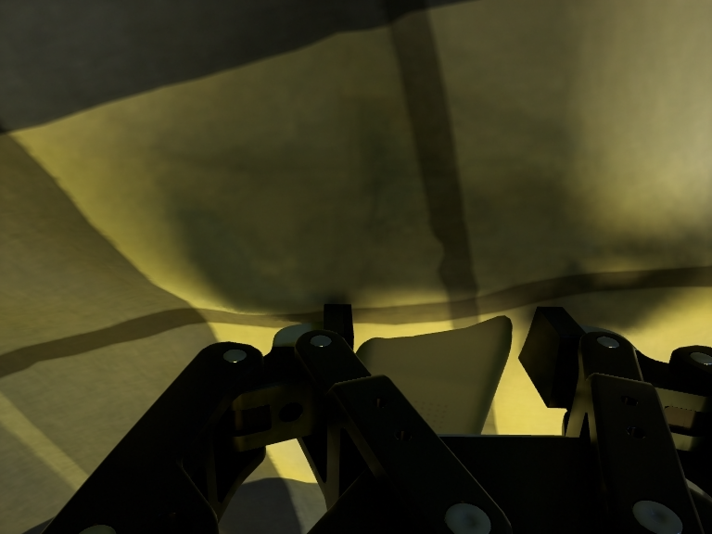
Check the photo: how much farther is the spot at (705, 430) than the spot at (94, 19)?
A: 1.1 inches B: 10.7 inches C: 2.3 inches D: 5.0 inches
A
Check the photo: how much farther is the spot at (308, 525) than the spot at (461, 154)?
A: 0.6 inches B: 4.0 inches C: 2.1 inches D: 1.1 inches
B
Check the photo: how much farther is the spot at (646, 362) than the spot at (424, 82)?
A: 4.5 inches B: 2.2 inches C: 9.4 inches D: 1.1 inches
D
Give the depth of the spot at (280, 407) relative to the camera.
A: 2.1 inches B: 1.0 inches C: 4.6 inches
C
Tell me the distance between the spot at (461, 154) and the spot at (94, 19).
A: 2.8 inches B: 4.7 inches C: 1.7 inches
A
